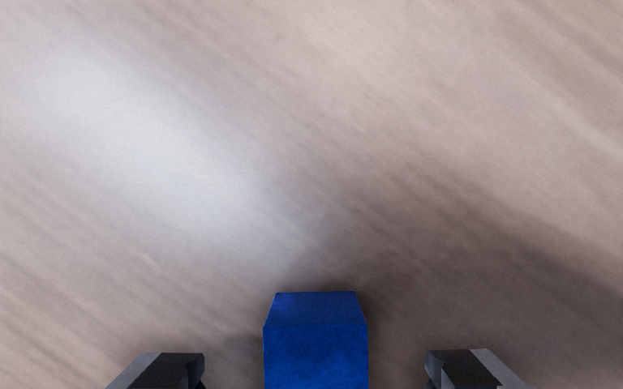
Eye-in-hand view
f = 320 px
estimated depth of pixel 533,302	10.1 cm.
pixel 256,86 depth value	9.9 cm.
pixel 517,190 depth (from camera)	9.9 cm.
pixel 158,79 depth estimate	10.0 cm.
